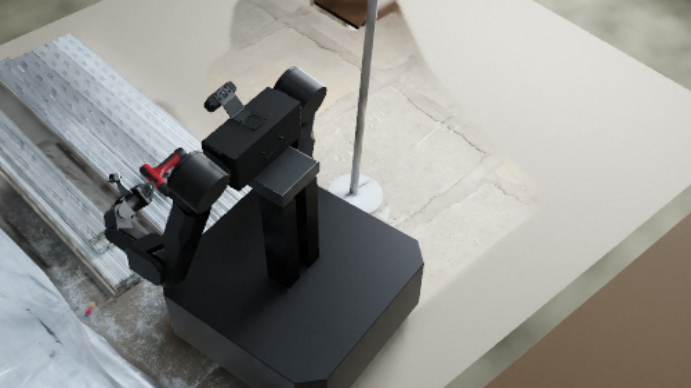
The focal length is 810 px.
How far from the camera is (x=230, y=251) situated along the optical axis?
2.417 m

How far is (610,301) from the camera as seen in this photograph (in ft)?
5.400

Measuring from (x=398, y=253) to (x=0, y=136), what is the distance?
1.560 meters

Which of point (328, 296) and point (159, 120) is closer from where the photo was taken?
point (328, 296)

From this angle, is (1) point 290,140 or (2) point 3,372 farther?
(2) point 3,372

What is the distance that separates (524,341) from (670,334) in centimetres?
93.5

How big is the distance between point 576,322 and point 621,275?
0.531ft

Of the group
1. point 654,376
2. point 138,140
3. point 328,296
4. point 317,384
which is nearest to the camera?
point 654,376

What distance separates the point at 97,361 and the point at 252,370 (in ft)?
1.727

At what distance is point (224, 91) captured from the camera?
2.030m

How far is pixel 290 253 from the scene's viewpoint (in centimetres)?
222.6

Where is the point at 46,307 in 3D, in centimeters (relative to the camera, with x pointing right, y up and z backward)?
(-96.1, -36.4, -256.1)

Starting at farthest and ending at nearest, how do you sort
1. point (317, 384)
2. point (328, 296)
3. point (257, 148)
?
point (328, 296), point (317, 384), point (257, 148)

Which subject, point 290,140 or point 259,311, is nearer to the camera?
point 290,140

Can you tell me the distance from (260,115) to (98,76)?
1.467 metres

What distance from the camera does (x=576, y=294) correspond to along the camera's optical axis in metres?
2.628

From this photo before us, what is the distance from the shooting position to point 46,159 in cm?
285.7

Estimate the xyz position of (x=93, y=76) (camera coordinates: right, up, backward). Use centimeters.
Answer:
(-102.3, 47.6, -325.5)

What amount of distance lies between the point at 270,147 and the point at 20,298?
3.649 ft

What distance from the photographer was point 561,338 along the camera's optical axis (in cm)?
158.6

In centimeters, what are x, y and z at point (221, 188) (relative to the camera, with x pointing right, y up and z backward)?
(-30.6, 1.4, -198.8)

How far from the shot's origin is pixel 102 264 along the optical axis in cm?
261.4

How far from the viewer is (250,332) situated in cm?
223.0
